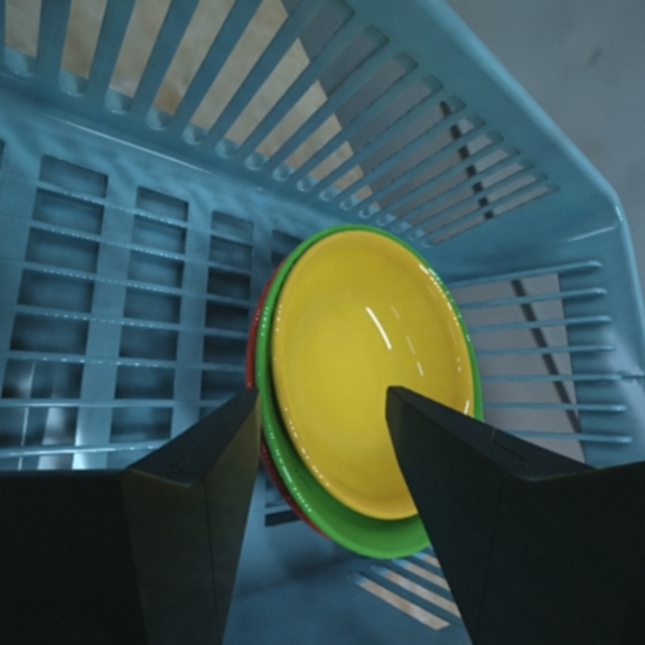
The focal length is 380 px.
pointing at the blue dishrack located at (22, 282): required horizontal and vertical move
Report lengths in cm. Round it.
Left 14 centimetres, then up 2 centimetres
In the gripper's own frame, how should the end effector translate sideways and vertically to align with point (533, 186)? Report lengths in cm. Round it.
Right 16 centimetres, then up 7 centimetres
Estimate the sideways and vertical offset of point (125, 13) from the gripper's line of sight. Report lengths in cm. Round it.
Left 7 centimetres, then up 13 centimetres
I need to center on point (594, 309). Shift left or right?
Right
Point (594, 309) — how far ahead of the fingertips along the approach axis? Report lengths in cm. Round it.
Approx. 17 centimetres
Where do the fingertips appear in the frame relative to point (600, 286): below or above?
Below
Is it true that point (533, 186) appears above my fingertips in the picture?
Yes
